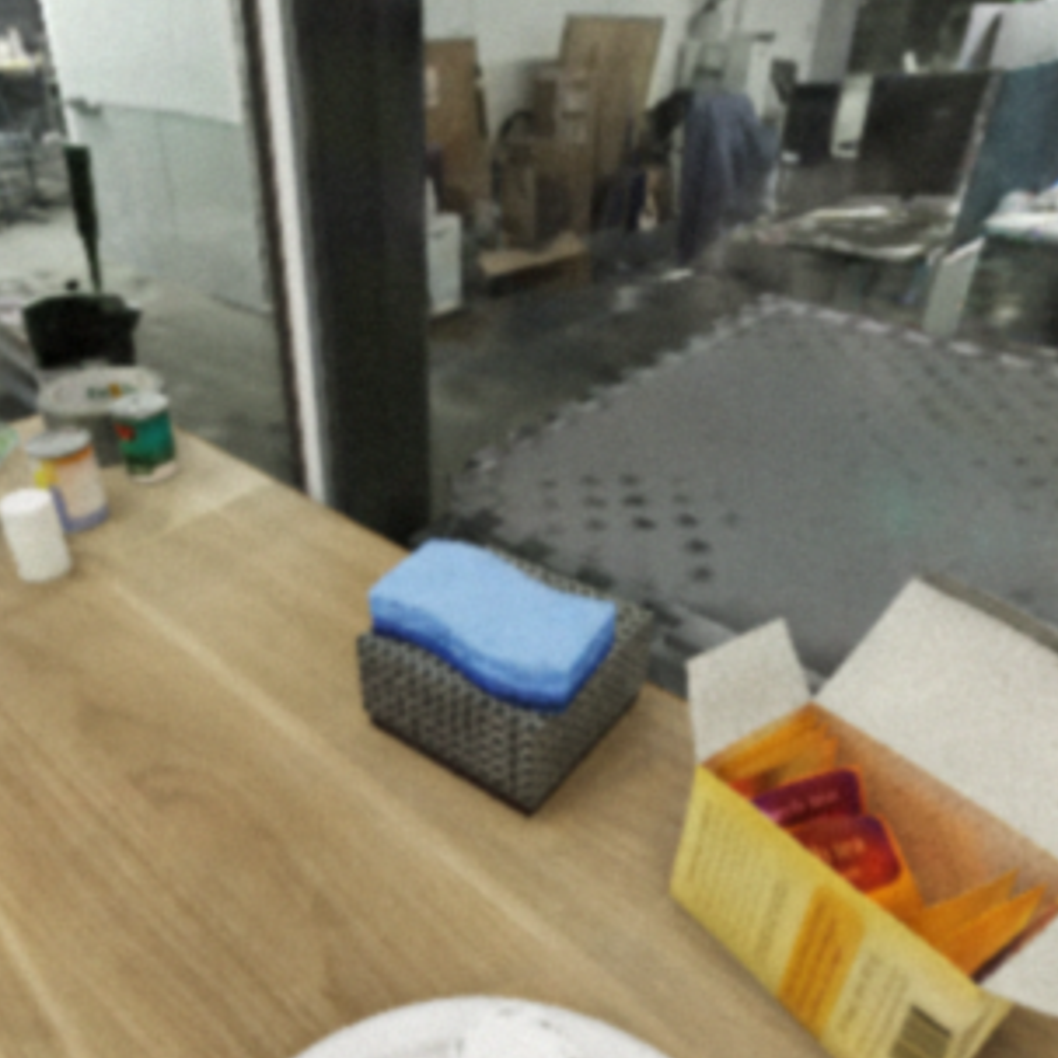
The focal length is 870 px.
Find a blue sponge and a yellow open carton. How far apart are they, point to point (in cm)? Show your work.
Blue sponge: pixel (427, 591), depth ≈ 42.6 cm
Yellow open carton: pixel (1056, 797), depth ≈ 30.6 cm
Difference in the image plane ≈ 23.2 cm
Depth difference = 42.6 − 30.6 = 12.0 cm
Total distance = √(difference in the image plane² + depth difference²) = √(23.2² + 12.0²) = 26.1 cm
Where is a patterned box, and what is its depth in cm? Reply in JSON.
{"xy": [389, 686], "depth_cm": 43.7}
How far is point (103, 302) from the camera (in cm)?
82.8
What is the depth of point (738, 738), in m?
0.345
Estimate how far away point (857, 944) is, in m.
0.293
